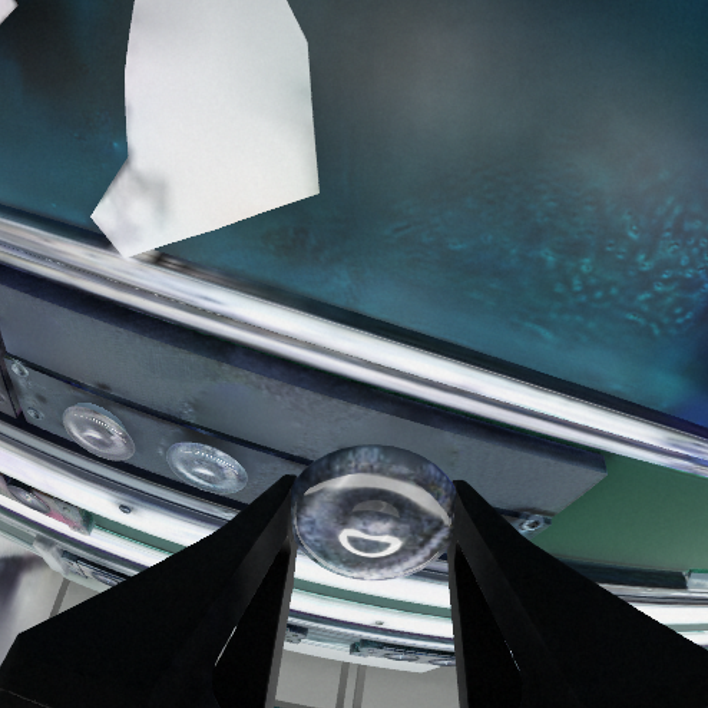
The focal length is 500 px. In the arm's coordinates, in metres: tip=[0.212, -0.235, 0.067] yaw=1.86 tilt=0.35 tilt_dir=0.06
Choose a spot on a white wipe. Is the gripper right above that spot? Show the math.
White wipe: pixel (187, 92)
Spot straight below the gripper: (398, 307)
Error right in the picture ≈ -0.059 m
Error up in the picture ≈ 0.071 m
Picture right, in the arm's axes = (cos(yaw), sin(yaw)) = (cos(1.86), sin(1.86)) = (-0.285, 0.958)
Picture up, in the arm's axes = (-sin(yaw), cos(yaw)) = (-0.958, -0.285)
Move = error right × picture right + error up × picture up = -0.059 × (-0.285, 0.958) + 0.071 × (-0.958, -0.285) = (-0.051, -0.077) m
Goal = tip + move = (0.212, -0.235) + (-0.051, -0.077) = (0.161, -0.312) m
Length of the move = √((-0.051)² + (-0.077)²) = 0.092 m
Lined up (within 0.02 m)? 0.092 ≥ 0.02, so no
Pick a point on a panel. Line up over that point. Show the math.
Panel: pixel (79, 520)
Spot straight below the gripper: (398, 307)
Error right in the picture ≈ -0.227 m
Error up in the picture ≈ -0.218 m
Picture right, in the arm's axes = (cos(yaw), sin(yaw)) = (cos(1.86), sin(1.86)) = (-0.285, 0.958)
Picture up, in the arm's axes = (-sin(yaw), cos(yaw)) = (-0.958, -0.285)
Move = error right × picture right + error up × picture up = -0.227 × (-0.285, 0.958) + (-0.218) × (-0.958, -0.285) = (0.274, -0.155) m
Goal = tip + move = (0.212, -0.235) + (0.274, -0.155) = (0.486, -0.390) m
Length of the move = √(0.274² + (-0.155)²) = 0.315 m
Lined up to begin with (within 0.02 m)? 0.315 ≥ 0.02, so no
